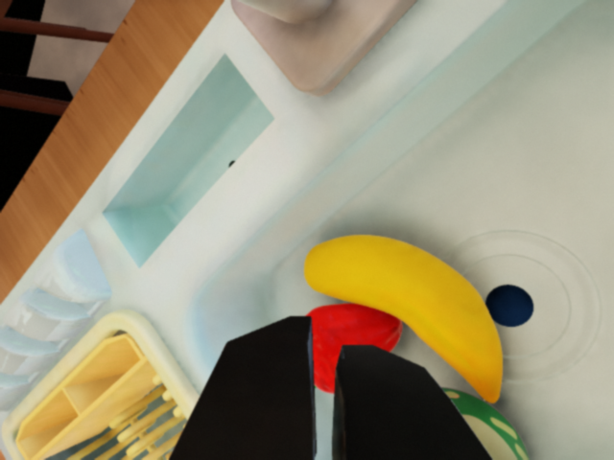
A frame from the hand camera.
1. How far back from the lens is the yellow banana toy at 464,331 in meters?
0.197 m
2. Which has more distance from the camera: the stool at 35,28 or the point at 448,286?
The stool at 35,28
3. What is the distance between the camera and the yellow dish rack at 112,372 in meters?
0.268 m
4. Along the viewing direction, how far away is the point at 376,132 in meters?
0.178 m
